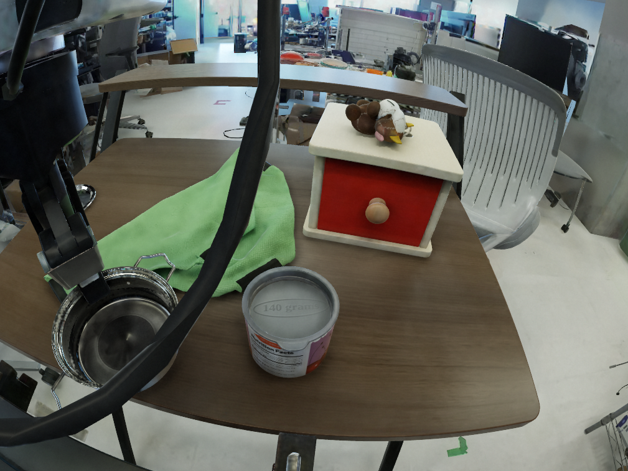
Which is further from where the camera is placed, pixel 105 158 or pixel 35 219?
pixel 105 158

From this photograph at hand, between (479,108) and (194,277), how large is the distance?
0.716m

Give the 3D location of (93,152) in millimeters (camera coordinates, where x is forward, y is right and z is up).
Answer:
(450, -400, 152)

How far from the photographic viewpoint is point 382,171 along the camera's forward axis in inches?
11.09

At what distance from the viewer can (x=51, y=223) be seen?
11.4 cm

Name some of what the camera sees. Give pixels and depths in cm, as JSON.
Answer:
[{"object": "wooden box", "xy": [360, 211], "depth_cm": 31.5}]

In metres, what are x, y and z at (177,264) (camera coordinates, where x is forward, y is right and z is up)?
(0.274, -0.130, -0.028)

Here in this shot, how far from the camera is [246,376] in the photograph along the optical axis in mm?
214

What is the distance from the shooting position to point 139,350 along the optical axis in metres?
0.188

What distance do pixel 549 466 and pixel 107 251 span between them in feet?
4.392

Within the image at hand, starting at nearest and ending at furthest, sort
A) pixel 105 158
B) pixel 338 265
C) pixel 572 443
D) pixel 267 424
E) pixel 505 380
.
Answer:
pixel 267 424, pixel 505 380, pixel 338 265, pixel 105 158, pixel 572 443

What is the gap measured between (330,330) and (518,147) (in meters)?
0.706

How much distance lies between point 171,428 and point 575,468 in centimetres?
139.4

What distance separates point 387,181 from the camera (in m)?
0.287

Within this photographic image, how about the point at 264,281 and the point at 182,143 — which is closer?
the point at 264,281

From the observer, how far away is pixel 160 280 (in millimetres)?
206

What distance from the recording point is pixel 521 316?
1140 mm

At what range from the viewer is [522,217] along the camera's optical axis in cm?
72.0
